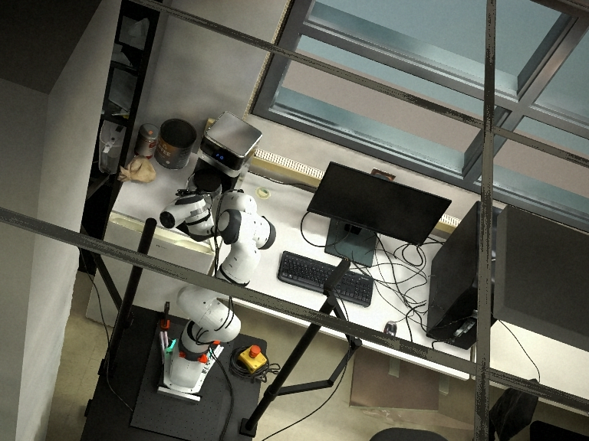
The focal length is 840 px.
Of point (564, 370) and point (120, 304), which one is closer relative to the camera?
point (120, 304)

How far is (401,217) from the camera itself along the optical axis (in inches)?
149.18

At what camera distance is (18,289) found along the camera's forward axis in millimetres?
1939

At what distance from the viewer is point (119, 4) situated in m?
1.844

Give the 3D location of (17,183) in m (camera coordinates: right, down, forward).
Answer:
(-0.545, -0.073, 1.652)

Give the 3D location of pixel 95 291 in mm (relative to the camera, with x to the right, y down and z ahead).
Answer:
(-938, 334, 3962)

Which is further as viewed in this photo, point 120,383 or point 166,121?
point 166,121

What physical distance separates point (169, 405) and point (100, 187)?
1.528 meters

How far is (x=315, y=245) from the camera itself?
155.47 inches

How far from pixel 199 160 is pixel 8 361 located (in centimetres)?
164.4

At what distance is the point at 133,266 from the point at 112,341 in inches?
18.69

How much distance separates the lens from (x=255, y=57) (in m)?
3.497

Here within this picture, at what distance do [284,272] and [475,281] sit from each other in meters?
0.850

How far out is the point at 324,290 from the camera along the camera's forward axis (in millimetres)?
3200

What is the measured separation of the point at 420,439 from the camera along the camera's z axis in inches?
148.73

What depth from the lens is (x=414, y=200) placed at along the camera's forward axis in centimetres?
370.2

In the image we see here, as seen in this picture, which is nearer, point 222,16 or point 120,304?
point 120,304
